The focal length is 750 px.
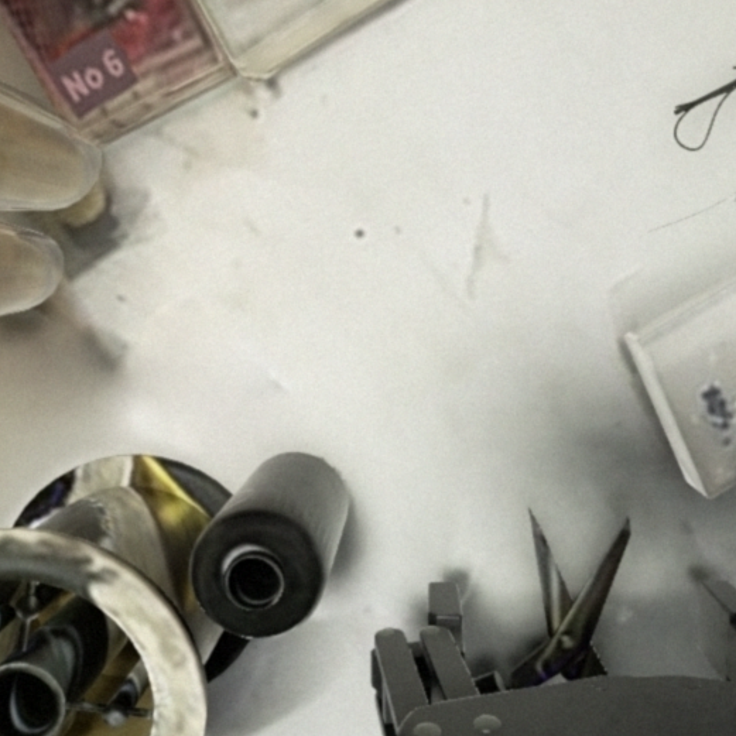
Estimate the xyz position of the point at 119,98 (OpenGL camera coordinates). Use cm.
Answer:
(-6.0, 6.6, -19.0)

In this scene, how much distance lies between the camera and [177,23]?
0.187m

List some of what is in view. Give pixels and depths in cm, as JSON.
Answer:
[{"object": "black cylinder", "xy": [279, 571], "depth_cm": 15.9}, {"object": "black scissors", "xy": [548, 661], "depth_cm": 21.0}]

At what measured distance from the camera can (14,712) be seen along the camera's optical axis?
0.167 metres

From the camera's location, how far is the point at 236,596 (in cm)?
16.1

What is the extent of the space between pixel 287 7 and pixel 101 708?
0.159 meters

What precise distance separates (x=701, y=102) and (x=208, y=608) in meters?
0.174

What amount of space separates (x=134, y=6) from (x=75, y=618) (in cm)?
14.6

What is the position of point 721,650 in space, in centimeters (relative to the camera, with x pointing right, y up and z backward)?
(8.5, -6.8, -17.2)

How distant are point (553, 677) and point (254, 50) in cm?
18.4

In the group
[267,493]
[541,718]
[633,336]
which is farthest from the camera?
[633,336]

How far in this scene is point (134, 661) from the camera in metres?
0.219

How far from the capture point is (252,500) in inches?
6.58

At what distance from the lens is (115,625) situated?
186mm

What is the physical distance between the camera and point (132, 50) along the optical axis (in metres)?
0.189

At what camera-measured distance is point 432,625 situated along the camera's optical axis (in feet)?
0.568

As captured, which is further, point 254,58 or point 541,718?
point 254,58
